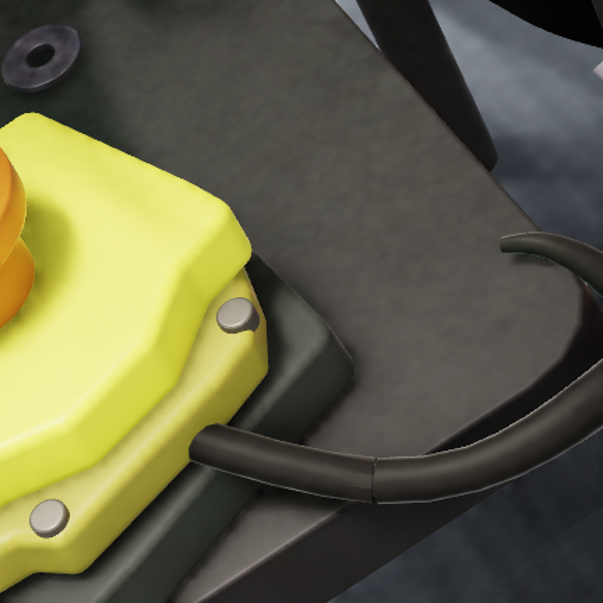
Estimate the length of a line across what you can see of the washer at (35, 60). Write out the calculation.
True span ~ 1.9 cm
Edge pixels: (3, 77), (80, 38)
Apparent span = sqrt((80 - 3)**2 + (77 - 38)**2) = 86 px
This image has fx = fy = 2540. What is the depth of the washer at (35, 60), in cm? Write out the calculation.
Depth = focal length * true span / apparent span = 2540 * 1.9 / 86 = 56.1 cm
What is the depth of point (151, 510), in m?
0.45
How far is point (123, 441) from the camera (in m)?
0.44
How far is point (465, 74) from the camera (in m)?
1.73
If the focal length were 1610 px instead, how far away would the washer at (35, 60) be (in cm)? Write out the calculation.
Depth = focal length * true span / apparent span = 1610 * 1.9 / 86 = 35.6 cm
